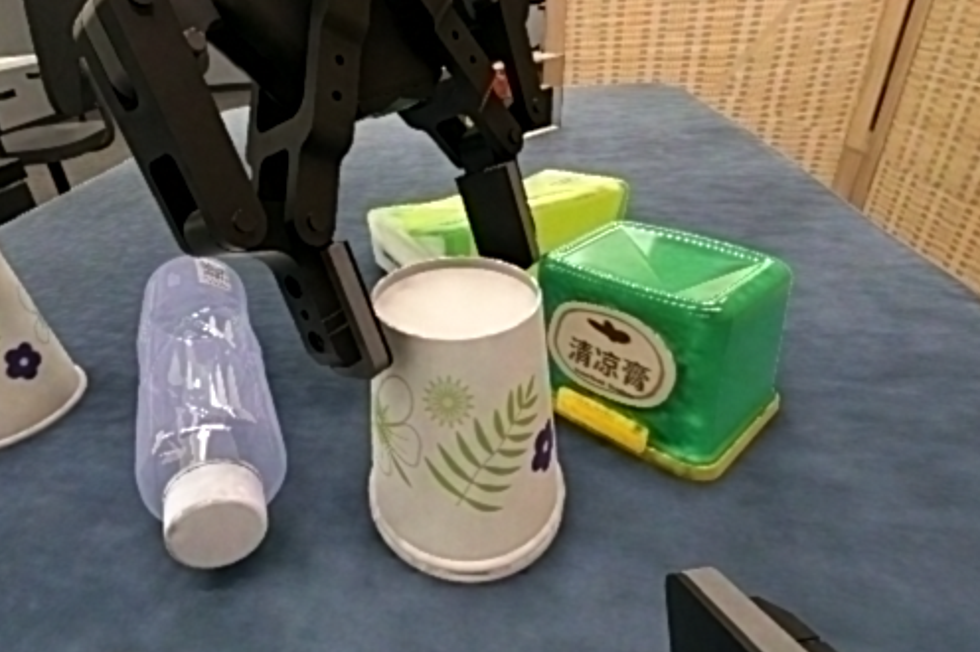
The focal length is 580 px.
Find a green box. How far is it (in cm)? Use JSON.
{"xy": [639, 325], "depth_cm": 21.7}
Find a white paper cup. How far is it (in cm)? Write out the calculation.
Location: (437, 502)
Endpoints: (467, 256), (467, 572)
Span in pixels = 572 − 256 = 316 px
Physical span ≈ 10.6 cm
Distance from the camera = focal length × physical span ÷ span in pixels = 580 × 10.6 ÷ 316 = 19.5 cm
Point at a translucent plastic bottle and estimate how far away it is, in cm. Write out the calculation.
Location: (228, 396)
Endpoints: (138, 393), (264, 374)
Span in pixels = √((264 − 138)² + (393 − 374)²) = 127 px
Physical span ≈ 4.9 cm
Distance from the camera = focal length × physical span ÷ span in pixels = 580 × 4.9 ÷ 127 = 22.4 cm
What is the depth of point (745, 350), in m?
0.214
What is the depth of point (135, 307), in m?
0.390
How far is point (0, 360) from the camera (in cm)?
26.8
